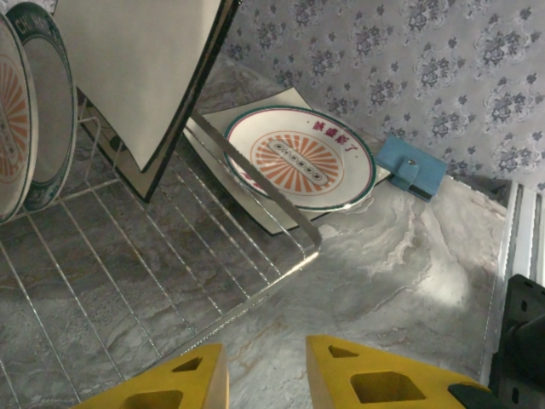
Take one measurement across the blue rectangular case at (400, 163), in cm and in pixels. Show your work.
Real size ≈ 9.6 cm
Opposite edges: (378, 152), (440, 184)
Size in pixels = √((440 − 378)² + (184 − 152)²) = 70 px
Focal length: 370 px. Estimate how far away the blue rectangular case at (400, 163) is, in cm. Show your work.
Distance = focal length × real size ÷ size in pixels = 370 × 9.6 ÷ 70 = 50.7 cm
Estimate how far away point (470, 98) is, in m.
0.56
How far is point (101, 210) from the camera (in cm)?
39.8
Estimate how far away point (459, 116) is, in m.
0.59
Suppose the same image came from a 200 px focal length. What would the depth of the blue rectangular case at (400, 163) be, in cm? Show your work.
Distance = focal length × real size ÷ size in pixels = 200 × 9.6 ÷ 70 = 27.4 cm
